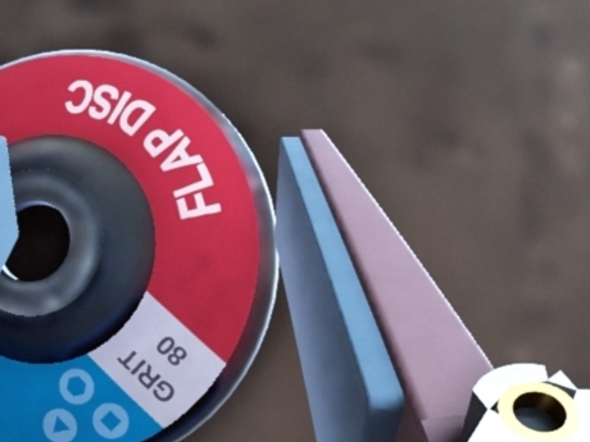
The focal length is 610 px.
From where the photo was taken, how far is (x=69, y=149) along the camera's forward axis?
114 millimetres

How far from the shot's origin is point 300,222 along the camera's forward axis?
0.079 meters

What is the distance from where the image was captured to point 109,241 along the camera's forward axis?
0.108 meters

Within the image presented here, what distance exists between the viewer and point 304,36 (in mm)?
135

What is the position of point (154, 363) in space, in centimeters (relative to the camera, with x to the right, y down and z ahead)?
(-2.5, 2.7, 10.7)

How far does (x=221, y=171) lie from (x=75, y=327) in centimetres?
4.1

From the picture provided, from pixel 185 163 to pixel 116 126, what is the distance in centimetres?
1.7

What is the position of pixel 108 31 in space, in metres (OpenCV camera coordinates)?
(-0.044, -0.045, 0.134)

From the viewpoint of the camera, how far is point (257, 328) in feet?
0.368

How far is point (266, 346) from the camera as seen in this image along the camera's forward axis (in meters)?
0.119

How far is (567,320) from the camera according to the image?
0.398ft

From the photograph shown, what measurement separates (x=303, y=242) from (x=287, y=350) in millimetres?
48

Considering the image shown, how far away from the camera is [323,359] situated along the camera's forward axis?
0.210 feet

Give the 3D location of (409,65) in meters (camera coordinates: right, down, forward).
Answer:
(0.027, -0.034, 0.134)

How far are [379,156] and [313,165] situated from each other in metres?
0.045

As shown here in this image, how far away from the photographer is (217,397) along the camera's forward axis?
0.358 feet

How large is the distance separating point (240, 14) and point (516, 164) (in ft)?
0.237
